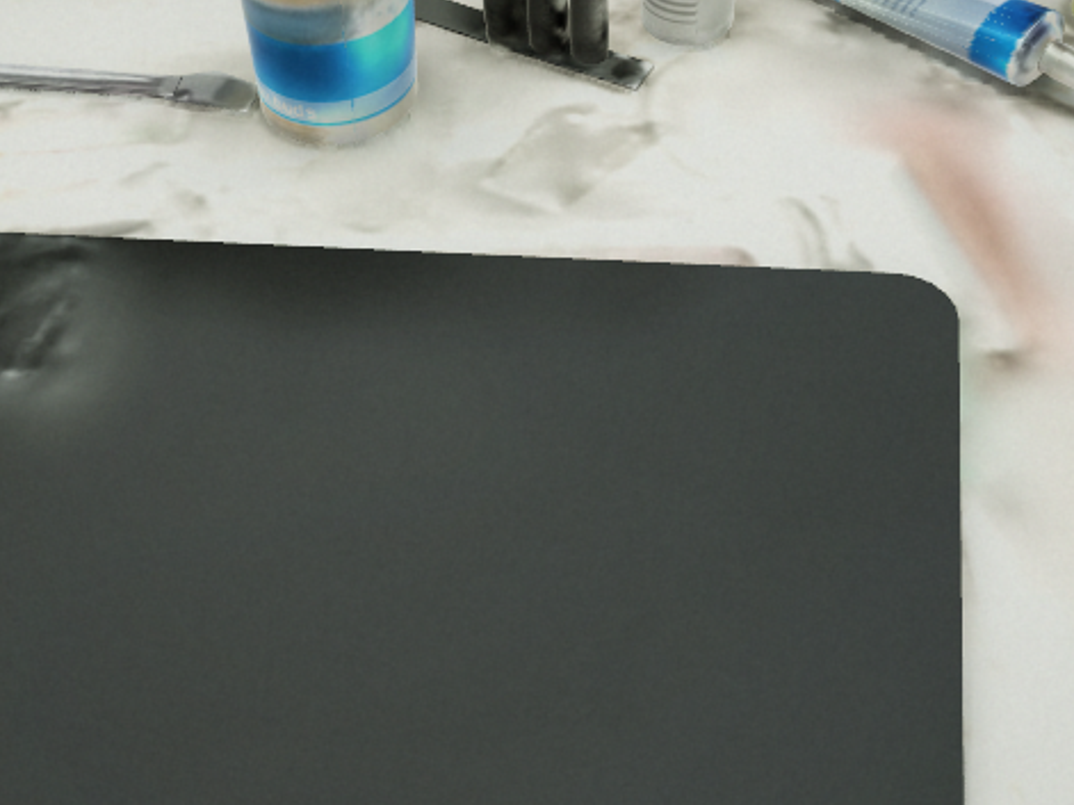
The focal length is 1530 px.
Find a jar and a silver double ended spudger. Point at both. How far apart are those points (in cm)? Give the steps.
Jar: pixel (350, 58), depth ≈ 39.2 cm
Silver double ended spudger: pixel (83, 78), depth ≈ 42.6 cm
Gap across the image ≈ 8.0 cm
Depth gap = 42.6 - 39.2 = 3.4 cm
Total distance = √(gap across the image² + depth gap²) = √(8.0² + 3.4²) = 8.7 cm
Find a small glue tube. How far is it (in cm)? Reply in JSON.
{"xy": [1006, 39], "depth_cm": 41.6}
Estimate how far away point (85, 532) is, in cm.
31.8
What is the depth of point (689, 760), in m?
0.28
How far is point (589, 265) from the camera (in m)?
0.37
